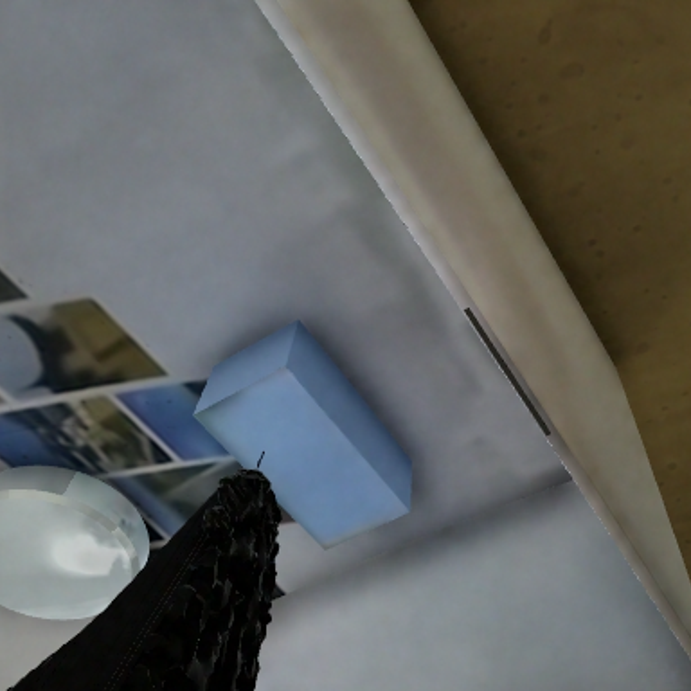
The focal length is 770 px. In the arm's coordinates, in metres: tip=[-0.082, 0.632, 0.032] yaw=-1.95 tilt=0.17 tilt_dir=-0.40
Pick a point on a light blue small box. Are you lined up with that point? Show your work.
Light blue small box: at (303, 441)
Where the gripper would land: (474, 219)
Gap right in the picture ≈ -0.050 m
Gap up in the picture ≈ -0.062 m
Picture right, in the arm's axes = (cos(yaw), sin(yaw)) = (cos(-1.95), sin(-1.95)) = (-0.370, -0.929)
Picture up, in the arm's axes = (-sin(yaw), cos(yaw)) = (0.929, -0.370)
Move = gap right × picture right + gap up × picture up = -0.050 × (-0.370, -0.929) + (-0.062) × (0.929, -0.370) = (-0.039, 0.069) m
Goal = tip + move = (-0.082, 0.632) + (-0.039, 0.069) = (-0.121, 0.701) m
Length of the move = √((-0.039)² + 0.069²) = 0.079 m
Lined up (within 0.02 m)? 0.079 ≥ 0.02, so no
